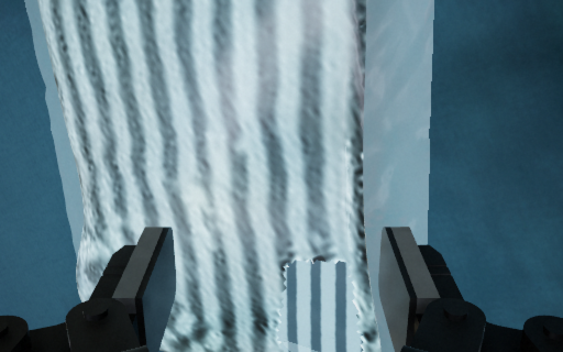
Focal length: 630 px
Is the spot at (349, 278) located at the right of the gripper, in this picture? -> yes
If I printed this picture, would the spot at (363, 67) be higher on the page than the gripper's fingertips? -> yes
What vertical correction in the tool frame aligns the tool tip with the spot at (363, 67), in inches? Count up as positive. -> +1.4
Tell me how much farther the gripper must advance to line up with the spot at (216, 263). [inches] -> 4.5
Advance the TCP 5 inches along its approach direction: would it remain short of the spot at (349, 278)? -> no
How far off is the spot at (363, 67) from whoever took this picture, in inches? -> 9.0
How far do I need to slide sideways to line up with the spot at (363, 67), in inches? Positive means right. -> +1.2
